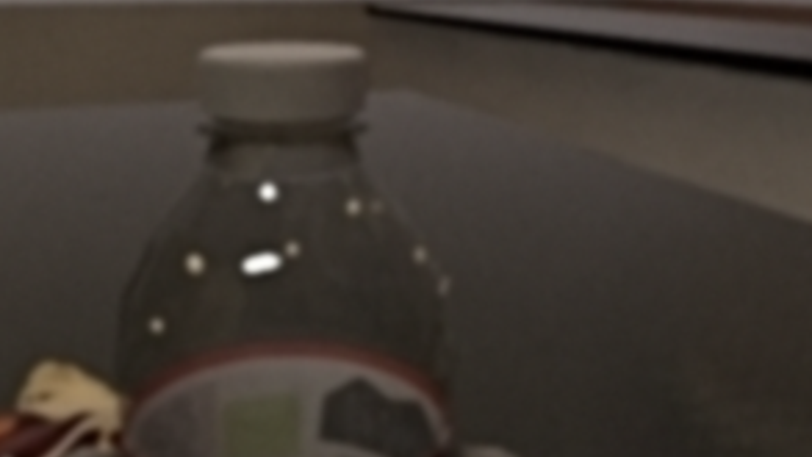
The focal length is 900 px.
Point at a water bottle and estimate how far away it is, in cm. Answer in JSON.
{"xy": [289, 339], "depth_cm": 13.9}
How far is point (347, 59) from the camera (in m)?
0.148
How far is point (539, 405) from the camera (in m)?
0.522
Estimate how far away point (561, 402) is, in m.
0.525
